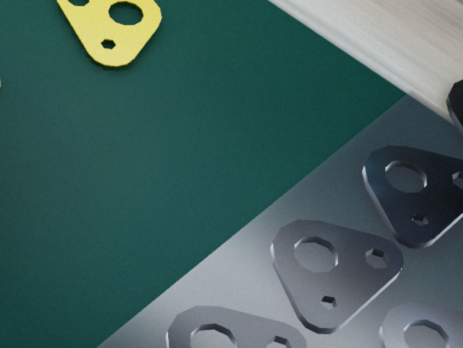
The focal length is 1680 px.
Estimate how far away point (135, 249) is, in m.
0.337
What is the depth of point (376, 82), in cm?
38.1
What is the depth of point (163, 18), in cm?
38.5
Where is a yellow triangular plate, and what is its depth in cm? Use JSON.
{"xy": [126, 39], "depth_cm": 37.7}
